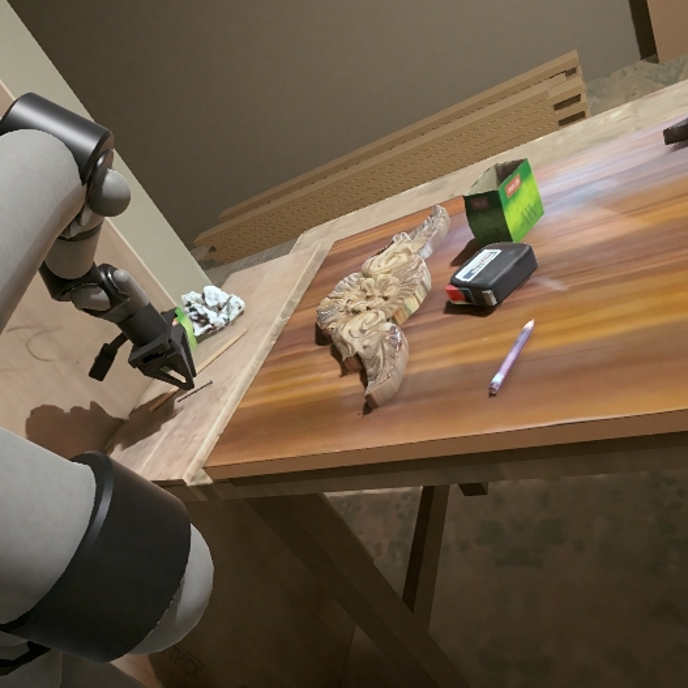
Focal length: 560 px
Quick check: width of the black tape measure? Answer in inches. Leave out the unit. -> 3.7
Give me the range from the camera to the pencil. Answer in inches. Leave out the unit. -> 19.0
